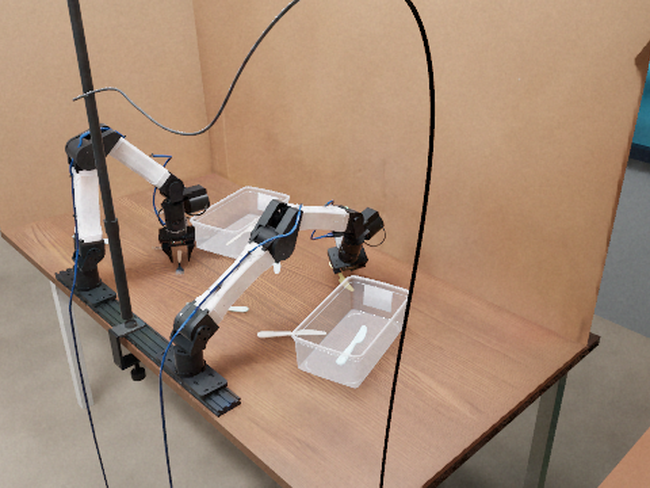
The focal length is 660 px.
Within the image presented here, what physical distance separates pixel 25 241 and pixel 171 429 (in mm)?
849

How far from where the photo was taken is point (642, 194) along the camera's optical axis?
2724mm

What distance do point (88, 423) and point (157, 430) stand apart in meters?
0.264

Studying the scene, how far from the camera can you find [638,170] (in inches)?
106.47

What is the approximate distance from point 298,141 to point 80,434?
1324mm

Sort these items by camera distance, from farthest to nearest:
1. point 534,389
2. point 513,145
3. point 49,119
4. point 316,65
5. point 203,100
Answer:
point 203,100 → point 49,119 → point 316,65 → point 513,145 → point 534,389

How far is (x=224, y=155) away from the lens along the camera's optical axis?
8.324 feet

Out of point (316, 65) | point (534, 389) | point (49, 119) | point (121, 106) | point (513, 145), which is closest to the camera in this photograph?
point (534, 389)

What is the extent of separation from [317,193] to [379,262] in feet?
1.175

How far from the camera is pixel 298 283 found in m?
1.884

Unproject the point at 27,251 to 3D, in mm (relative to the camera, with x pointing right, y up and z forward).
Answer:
(-910, -23, 2065)

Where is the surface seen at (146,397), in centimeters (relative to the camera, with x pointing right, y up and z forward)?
(-69.2, -59.9, 260.1)

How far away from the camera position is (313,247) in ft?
6.824

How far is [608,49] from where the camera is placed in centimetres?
133.8

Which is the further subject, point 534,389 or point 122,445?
point 122,445

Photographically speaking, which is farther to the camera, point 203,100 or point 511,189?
point 203,100

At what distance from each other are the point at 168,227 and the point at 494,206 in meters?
0.909

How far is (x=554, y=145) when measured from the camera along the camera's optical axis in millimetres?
1499

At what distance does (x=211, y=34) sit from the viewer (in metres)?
2.341

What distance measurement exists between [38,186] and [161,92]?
0.532 metres

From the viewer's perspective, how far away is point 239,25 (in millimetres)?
2212

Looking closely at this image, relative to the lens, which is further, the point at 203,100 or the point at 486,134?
the point at 203,100

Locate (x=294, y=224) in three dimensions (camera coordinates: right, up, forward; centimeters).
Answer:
(-7.0, 4.5, 151.8)
